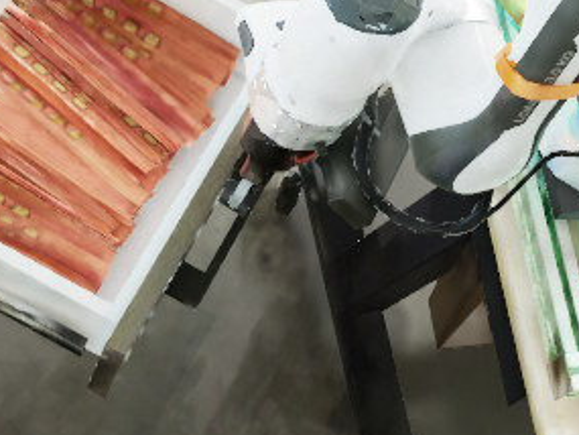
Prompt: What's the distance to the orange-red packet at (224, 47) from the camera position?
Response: The camera is 1.3m from the orange-red packet at (224, 47).

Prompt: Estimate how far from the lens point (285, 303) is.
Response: Estimated at 2.1m.

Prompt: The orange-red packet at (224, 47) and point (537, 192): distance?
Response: That's roughly 0.4m.

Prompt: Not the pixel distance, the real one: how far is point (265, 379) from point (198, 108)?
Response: Somewhere around 0.8m.

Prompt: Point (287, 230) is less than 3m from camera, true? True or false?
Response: True

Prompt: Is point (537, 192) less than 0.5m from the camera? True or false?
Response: False

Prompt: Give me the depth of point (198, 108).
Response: Close to 1.3m.

